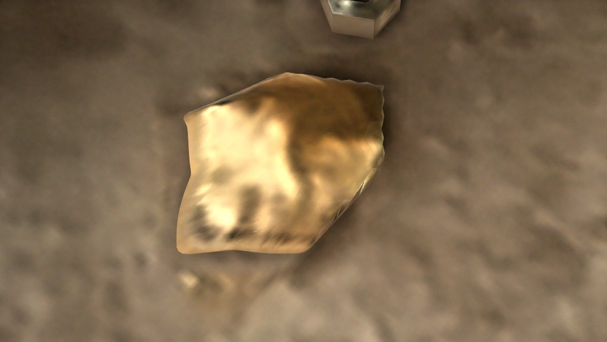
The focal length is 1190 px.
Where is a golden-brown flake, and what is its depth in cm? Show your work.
Pixel: (285, 136)
Edge pixels: (189, 163), (382, 162)
Apparent size = √((382 − 189)² + (163 − 162)²) = 193 px
Physical size ≈ 5.0 cm
Depth = focal length × physical size / apparent size = 1190 × 5.0 / 193 = 30.8 cm
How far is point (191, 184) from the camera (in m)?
0.30
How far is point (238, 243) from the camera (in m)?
0.29
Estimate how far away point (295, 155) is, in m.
0.29
